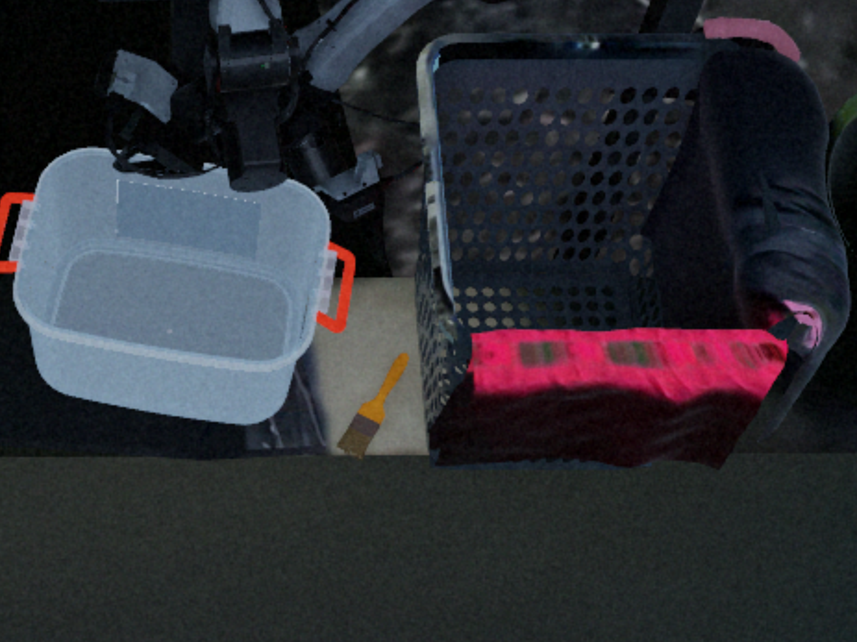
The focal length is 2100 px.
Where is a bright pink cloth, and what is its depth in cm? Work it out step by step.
Pixel: (515, 402)
Endpoints: (452, 395), (762, 399)
Apparent size = sqrt((762 - 452)^2 + (399 - 395)^2) = 310 px
True size: about 29.0 cm
Distance = focal length * true size / apparent size = 2100 * 29.0 / 310 = 196.5 cm
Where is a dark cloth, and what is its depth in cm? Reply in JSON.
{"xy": [730, 285], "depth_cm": 202.0}
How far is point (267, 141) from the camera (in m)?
2.000
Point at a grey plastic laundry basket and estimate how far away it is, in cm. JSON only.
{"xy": [469, 60], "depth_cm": 204.6}
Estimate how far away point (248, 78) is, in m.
1.969
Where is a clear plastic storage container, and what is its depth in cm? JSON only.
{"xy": [100, 261], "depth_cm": 232.5}
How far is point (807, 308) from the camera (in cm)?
187.9
